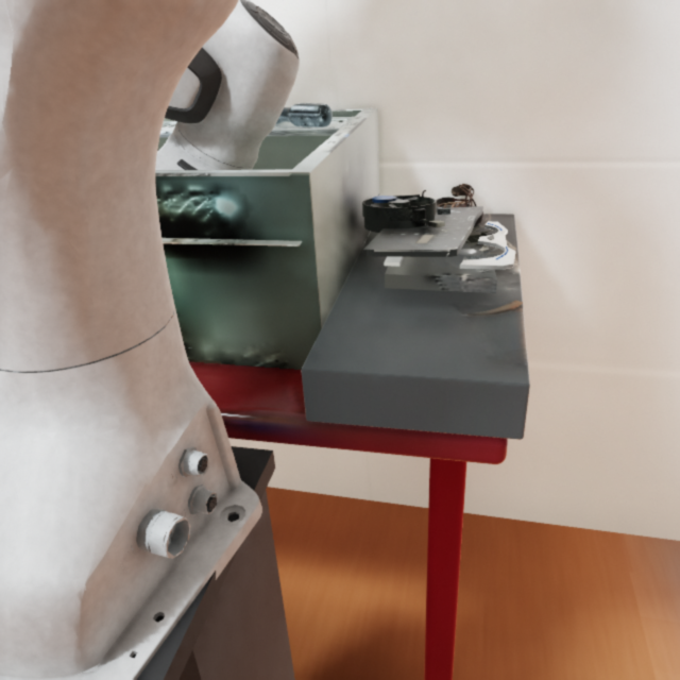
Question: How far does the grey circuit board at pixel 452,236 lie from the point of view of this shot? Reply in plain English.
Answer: Looks like 582 millimetres.

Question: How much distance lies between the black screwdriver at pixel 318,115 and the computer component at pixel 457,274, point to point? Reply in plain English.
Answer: That's roughly 287 millimetres.

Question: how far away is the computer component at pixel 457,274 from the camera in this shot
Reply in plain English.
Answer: Close to 548 millimetres.

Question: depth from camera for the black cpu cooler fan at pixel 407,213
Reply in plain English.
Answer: That's 614 millimetres.

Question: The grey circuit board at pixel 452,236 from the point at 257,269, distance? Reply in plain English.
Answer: Just about 198 millimetres.

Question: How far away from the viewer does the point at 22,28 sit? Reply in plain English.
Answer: Estimated at 217 millimetres.

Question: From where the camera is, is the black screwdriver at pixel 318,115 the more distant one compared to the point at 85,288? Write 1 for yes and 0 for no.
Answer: 1

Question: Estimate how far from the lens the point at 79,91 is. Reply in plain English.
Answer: I'd say 237 millimetres.

